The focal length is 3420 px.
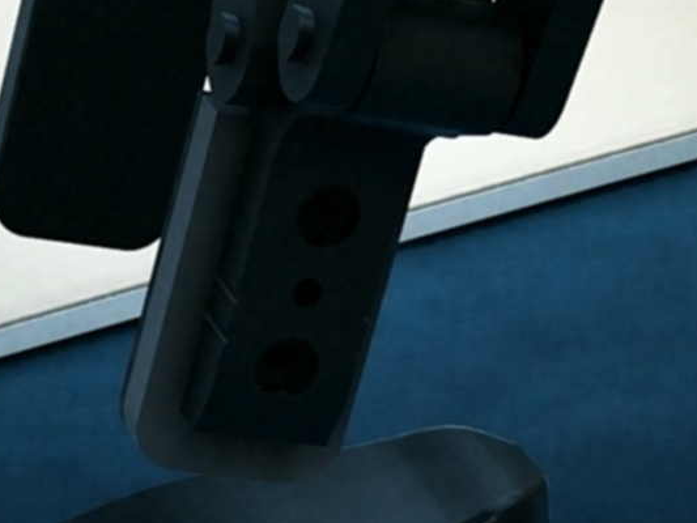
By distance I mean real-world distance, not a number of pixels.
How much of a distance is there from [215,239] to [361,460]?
0.067m

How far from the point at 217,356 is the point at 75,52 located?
0.071 meters

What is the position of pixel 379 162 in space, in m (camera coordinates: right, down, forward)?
(0.003, -0.009, 0.326)

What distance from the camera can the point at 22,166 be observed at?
39.3cm

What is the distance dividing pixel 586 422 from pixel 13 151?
143mm

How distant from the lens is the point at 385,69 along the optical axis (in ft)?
0.994

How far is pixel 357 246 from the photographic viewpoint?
0.329 m

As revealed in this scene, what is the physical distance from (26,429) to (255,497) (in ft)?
0.468

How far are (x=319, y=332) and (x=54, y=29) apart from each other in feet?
0.239

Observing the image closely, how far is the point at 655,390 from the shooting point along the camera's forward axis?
0.517 metres

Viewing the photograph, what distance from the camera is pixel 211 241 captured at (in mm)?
332

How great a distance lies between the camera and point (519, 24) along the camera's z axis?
310 millimetres

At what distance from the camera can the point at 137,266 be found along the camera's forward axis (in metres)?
0.557

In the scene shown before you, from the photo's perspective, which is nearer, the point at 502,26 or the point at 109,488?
the point at 502,26

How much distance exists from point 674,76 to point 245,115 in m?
0.293

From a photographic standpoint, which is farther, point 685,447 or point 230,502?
point 685,447

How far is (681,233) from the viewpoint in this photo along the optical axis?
56.9 centimetres

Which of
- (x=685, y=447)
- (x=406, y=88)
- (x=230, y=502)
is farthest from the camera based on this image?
(x=685, y=447)

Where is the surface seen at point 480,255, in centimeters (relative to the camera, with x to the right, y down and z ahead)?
(2.2, -0.1, 56.7)

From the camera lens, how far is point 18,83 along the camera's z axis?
38.9 cm

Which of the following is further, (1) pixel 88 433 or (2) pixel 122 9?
(1) pixel 88 433

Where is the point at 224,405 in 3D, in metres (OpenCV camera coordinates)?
(-0.012, 0.014, 0.332)

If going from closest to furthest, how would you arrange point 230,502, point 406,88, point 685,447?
1. point 406,88
2. point 230,502
3. point 685,447
